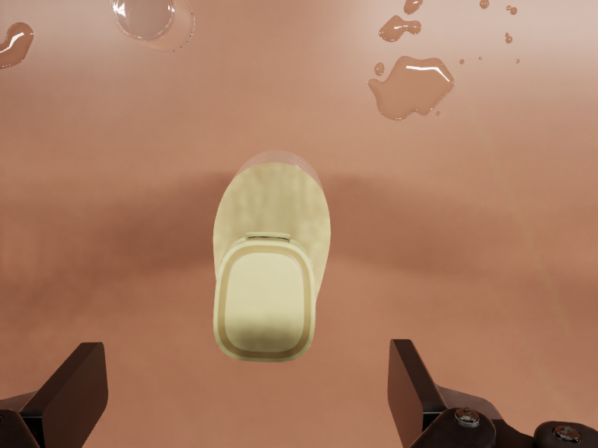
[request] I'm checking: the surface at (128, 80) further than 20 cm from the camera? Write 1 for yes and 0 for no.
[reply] 1
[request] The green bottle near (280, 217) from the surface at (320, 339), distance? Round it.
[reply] Approximately 25 cm
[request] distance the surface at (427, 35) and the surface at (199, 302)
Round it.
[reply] Approximately 29 cm
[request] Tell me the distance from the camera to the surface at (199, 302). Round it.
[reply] Approximately 44 cm
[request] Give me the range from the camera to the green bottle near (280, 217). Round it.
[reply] Approximately 22 cm
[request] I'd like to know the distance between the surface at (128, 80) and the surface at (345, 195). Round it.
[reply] Approximately 20 cm
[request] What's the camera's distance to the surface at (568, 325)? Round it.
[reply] Approximately 45 cm
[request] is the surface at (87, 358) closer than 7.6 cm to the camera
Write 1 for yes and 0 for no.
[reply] 0
